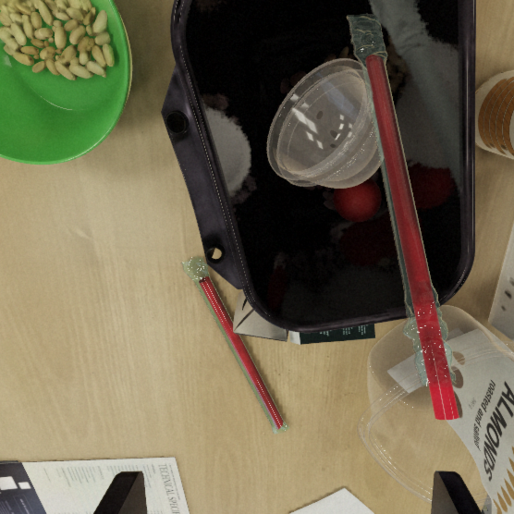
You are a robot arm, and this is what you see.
* **Image vertical correction to aim the fingers at the green bowl seen at <50, 117>:** Up.
* **the spot at pixel <311, 12> vs the spot at pixel <29, 11> closer to fingers:** The spot at pixel <311, 12>.
* **the green bowl seen at <50, 117> camera distance:** 31.5 centimeters.
* **range to the red stick seen at <224, 321> from gripper tips:** 28.4 centimeters.
